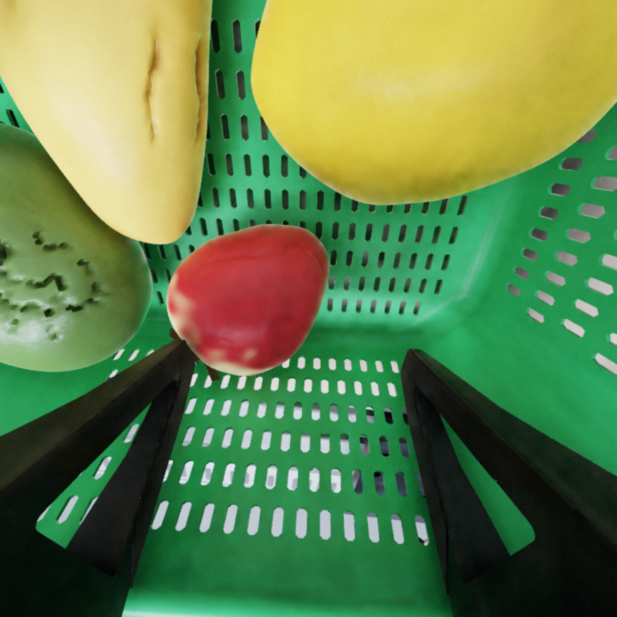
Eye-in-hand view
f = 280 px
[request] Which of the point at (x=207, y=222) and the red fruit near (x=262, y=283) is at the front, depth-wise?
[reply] The red fruit near (x=262, y=283)
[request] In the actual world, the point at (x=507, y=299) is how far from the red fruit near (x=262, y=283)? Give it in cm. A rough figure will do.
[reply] 10 cm
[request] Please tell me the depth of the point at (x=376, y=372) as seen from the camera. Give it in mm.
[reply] 128 mm
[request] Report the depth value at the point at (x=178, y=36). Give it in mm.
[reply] 65 mm
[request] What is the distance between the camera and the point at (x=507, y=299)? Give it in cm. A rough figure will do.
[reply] 11 cm
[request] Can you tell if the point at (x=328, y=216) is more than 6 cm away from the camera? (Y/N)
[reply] Y
